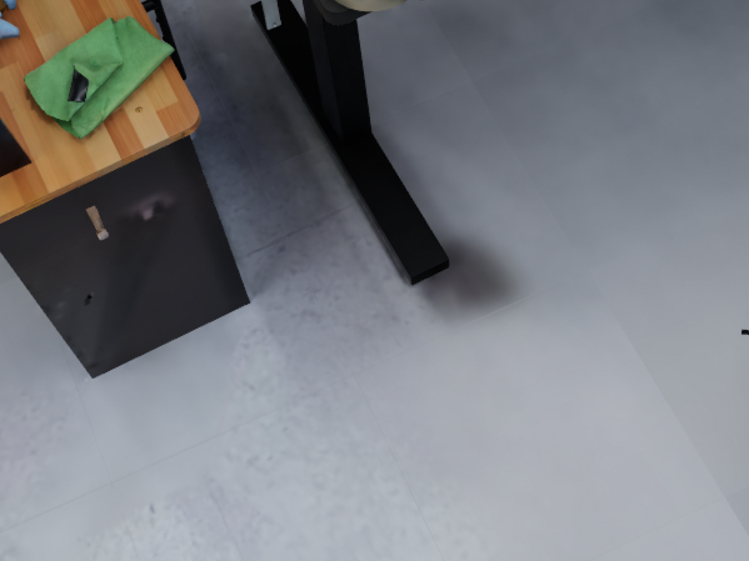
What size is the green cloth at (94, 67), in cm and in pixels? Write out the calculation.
Real size ~ 16.0 cm
Edge pixels: (48, 114), (139, 23)
Apparent size = sqrt((139 - 48)**2 + (114 - 23)**2) = 129 px
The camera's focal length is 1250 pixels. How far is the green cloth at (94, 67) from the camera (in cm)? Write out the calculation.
Distance from the camera = focal length * real size / apparent size = 1250 * 16.0 / 129 = 155.0 cm
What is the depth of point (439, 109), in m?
2.10
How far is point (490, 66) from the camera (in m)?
2.13
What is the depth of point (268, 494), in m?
1.84
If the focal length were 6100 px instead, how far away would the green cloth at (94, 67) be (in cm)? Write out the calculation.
Distance from the camera = focal length * real size / apparent size = 6100 * 16.0 / 129 = 756.6 cm
